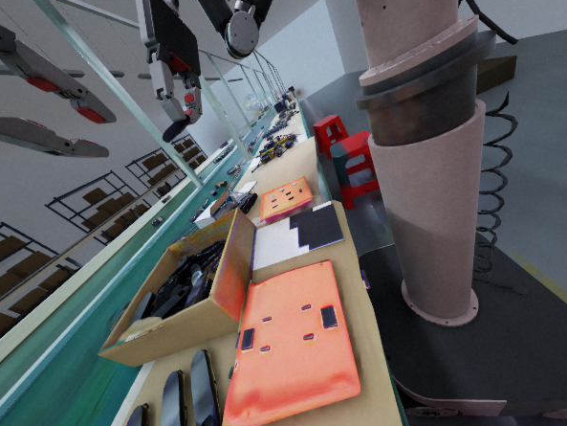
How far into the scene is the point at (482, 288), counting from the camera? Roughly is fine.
roughly 57 cm
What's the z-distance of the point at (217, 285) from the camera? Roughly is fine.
roughly 26 cm
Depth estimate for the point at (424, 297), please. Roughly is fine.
roughly 52 cm
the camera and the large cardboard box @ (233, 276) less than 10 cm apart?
no
